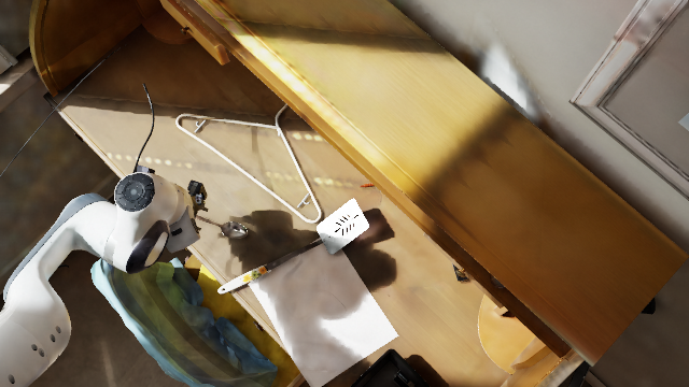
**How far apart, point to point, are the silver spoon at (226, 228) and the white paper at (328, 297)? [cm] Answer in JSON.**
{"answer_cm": 28}

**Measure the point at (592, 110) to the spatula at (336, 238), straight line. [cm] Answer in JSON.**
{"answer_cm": 67}

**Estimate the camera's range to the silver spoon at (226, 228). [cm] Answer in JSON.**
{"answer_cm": 157}

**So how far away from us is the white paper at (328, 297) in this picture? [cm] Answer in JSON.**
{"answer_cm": 152}

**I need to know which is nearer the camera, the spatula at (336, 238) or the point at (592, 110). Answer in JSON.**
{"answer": "point at (592, 110)"}

